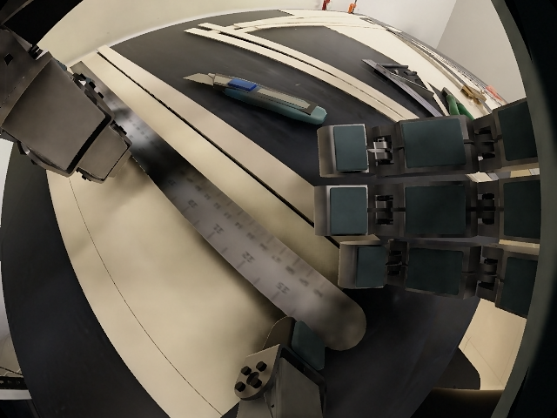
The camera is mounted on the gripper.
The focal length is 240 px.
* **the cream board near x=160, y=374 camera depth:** 10 cm.
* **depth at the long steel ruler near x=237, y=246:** 13 cm.
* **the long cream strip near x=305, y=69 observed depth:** 28 cm.
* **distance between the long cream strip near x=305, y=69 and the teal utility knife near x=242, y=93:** 12 cm.
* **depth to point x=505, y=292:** 6 cm.
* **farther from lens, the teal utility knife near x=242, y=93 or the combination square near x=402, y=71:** The combination square.
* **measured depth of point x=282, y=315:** 12 cm.
